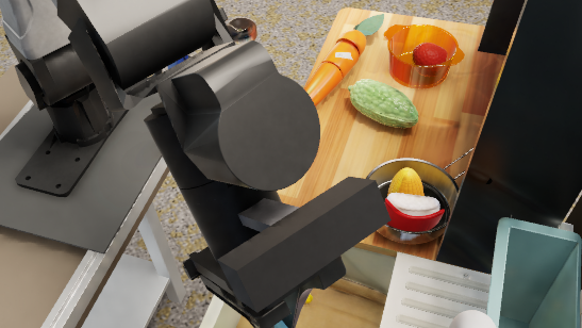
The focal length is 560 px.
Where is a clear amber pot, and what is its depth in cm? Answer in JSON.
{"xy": [410, 38], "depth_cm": 72.0}
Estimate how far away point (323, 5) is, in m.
1.725
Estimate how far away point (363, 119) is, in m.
0.668
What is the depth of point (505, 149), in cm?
40.8
